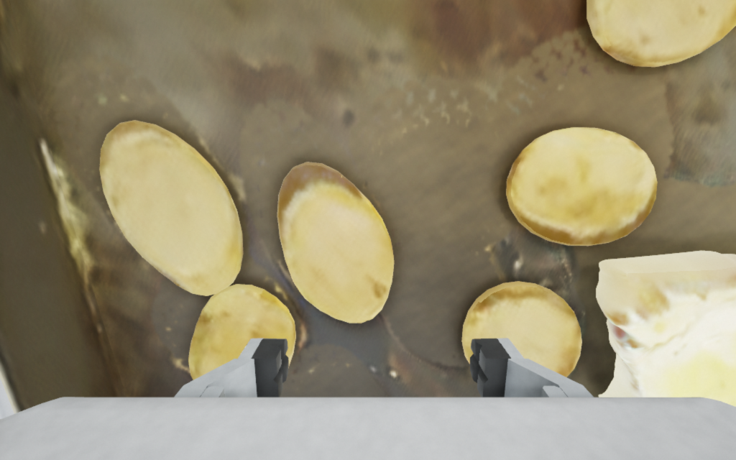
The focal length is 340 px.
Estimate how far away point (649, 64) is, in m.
0.190
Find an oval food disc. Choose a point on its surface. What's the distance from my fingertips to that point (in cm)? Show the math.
Where the fingertips would meet: at (379, 351), depth ≈ 14.6 cm
Oval food disc: at (327, 263), depth ≈ 21.1 cm
Forward = object depth − fingertip depth = 21.1 − 14.6 = 6.5 cm
Right of the fingertips ≈ -3.0 cm
Down from the fingertips ≈ -3.2 cm
Distance = √(forward² + right² + down²) = √(6.5² + (-3.0)² + (-3.2)²) = 7.8 cm
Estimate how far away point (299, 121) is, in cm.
20.3
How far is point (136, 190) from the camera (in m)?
0.201
